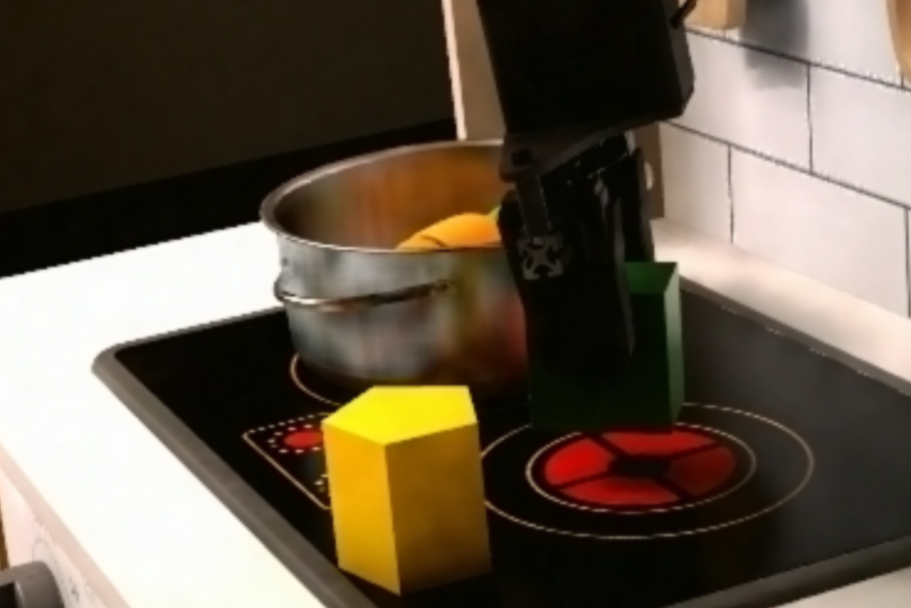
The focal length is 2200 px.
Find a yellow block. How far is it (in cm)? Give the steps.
Location: (403, 453)
Edges: (396, 388), (418, 590)
Span in the image = √((418 − 396)² + (590 − 388)²) = 203 px
Physical span ≈ 5.2 cm
Distance = focal length × physical span / span in the image = 2200 × 5.2 / 203 = 56.4 cm
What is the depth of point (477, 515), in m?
0.54
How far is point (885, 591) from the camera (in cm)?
51.6
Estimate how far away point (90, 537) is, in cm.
60.2
